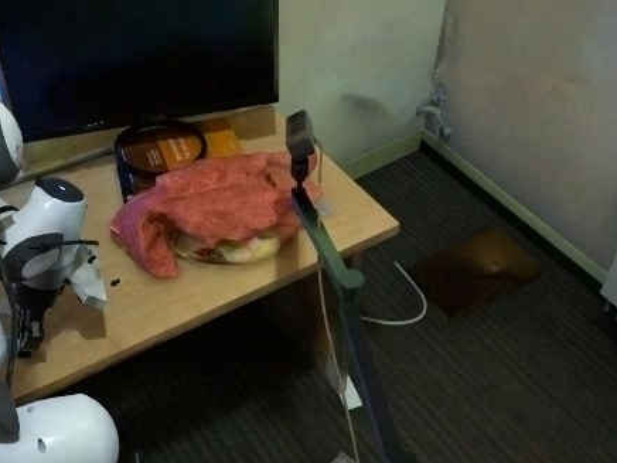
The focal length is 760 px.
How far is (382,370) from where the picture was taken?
7.487 ft

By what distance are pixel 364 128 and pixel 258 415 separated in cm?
115.4

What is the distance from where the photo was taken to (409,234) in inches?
107.17

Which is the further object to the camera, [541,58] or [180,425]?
[541,58]

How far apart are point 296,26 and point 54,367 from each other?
1341mm

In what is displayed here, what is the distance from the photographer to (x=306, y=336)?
224.5 centimetres

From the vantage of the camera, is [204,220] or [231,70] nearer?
[204,220]

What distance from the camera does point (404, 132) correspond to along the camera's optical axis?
2964 millimetres

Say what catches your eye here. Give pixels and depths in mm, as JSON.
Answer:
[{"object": "red cloth", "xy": [244, 208], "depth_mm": 1464}]

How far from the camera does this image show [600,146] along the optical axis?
2.308 meters

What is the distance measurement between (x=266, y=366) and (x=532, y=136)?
1164 millimetres

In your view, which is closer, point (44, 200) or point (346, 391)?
point (44, 200)

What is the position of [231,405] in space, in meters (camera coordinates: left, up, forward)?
(0.219, -0.494, 2.176)

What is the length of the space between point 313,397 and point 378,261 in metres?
0.603

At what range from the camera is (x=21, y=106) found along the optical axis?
150.4 centimetres

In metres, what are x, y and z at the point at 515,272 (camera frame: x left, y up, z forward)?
(-0.698, -0.138, 2.544)

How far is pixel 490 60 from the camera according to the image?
257.9 cm

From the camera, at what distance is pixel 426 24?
2673 millimetres
